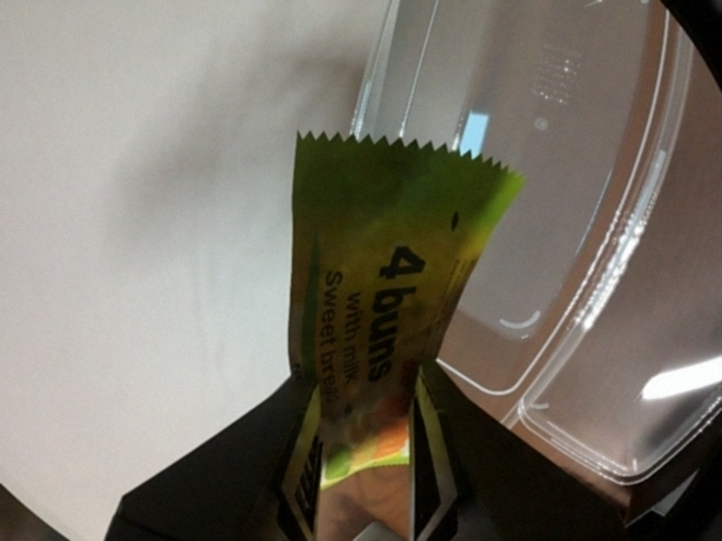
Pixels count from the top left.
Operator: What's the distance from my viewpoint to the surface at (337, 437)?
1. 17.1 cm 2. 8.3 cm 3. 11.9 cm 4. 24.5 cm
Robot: 2.
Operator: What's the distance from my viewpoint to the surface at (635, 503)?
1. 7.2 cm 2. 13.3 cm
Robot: 2.
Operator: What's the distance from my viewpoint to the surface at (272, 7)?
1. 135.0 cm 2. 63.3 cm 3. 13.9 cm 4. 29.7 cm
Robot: 3.
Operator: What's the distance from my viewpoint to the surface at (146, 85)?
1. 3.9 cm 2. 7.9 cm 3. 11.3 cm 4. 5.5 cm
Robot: 3.
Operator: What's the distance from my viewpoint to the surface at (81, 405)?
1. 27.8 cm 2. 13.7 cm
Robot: 2.
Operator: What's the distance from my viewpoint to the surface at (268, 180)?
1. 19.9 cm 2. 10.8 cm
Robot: 1.
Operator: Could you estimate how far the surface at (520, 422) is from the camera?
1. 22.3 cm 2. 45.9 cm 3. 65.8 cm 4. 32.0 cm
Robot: 1.
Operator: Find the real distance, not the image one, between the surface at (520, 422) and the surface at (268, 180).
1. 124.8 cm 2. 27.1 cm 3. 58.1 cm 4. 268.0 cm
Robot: 2.
